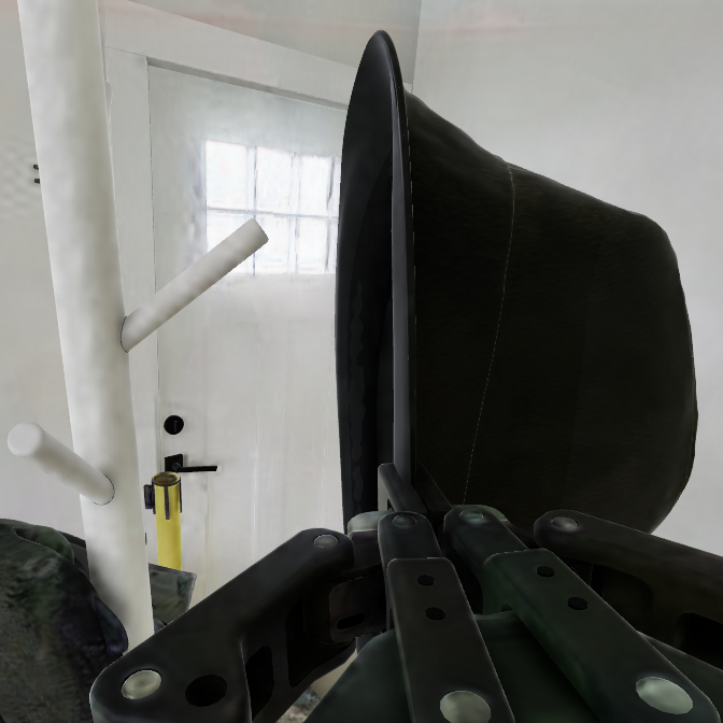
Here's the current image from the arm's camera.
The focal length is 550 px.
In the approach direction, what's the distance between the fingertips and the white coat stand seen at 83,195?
180 millimeters
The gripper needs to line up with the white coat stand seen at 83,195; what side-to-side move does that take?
left 144 millimeters
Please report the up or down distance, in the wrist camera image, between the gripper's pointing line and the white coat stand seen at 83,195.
up 101 millimeters
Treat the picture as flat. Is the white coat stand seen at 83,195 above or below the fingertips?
above
